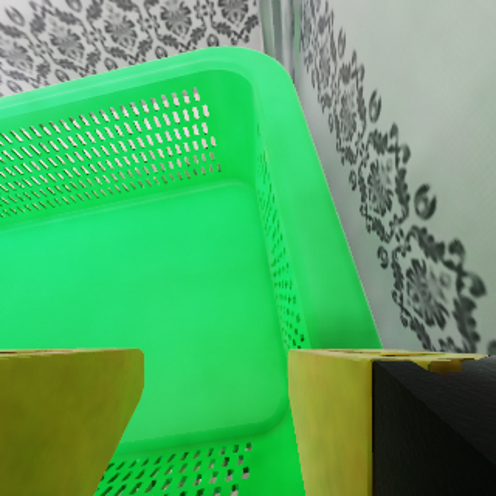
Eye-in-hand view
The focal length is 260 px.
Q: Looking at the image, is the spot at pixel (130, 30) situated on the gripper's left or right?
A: left
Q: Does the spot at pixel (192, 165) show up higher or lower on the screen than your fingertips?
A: higher
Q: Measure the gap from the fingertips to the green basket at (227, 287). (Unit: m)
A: around 0.116 m
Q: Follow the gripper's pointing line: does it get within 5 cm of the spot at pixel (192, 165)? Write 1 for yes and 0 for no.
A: 0
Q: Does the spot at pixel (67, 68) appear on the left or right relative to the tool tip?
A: left
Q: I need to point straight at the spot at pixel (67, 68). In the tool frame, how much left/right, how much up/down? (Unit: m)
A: left: 0.203 m, up: 0.239 m
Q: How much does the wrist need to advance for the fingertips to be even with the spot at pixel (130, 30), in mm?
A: around 191 mm
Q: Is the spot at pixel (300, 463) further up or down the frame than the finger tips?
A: down
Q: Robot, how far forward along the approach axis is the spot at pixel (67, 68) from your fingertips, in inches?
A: around 8.4 in
